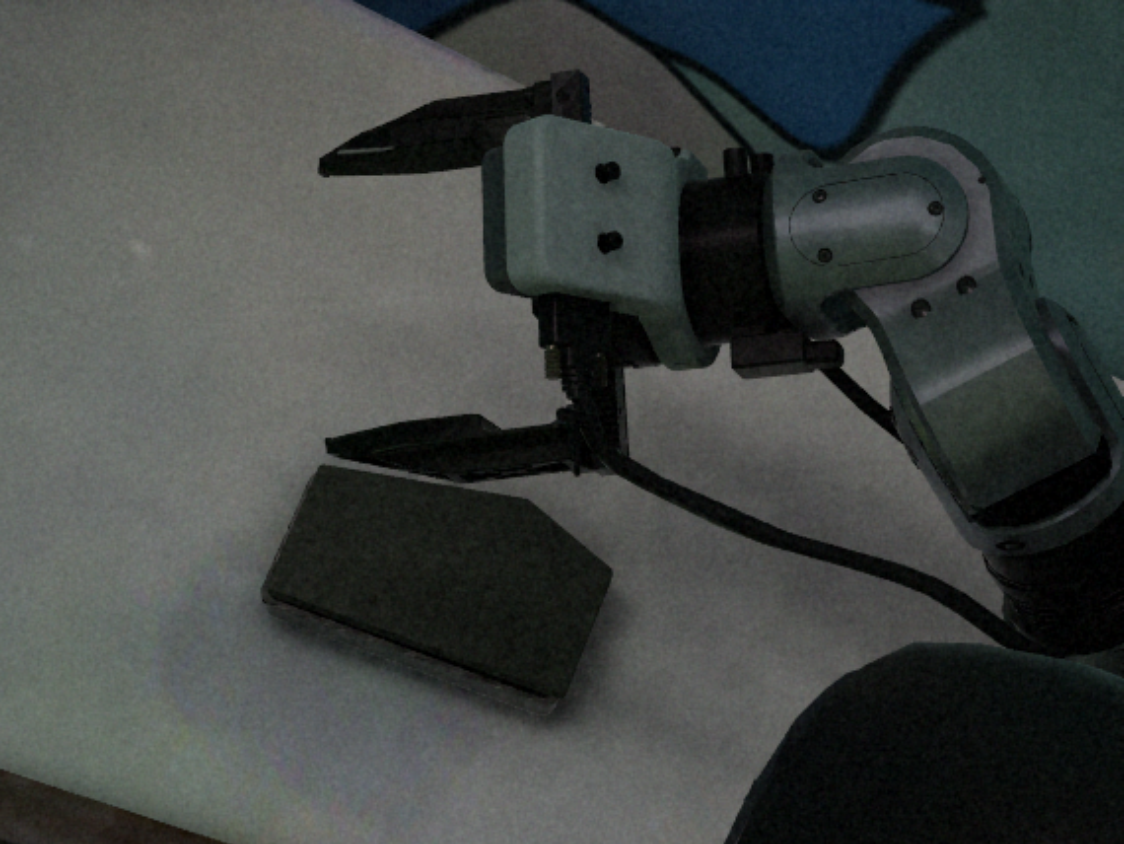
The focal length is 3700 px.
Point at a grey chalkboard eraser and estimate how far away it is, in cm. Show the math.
Location: (393, 578)
Opposite edges: (291, 518), (591, 629)
Size in the image = √((591 - 291)² + (629 - 518)²) = 320 px
Physical size ≈ 10.9 cm
Distance = focal length × physical size / size in the image = 3700 × 10.9 / 320 = 126.0 cm
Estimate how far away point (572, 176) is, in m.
1.024
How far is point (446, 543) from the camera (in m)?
1.264
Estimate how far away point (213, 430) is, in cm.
131.2
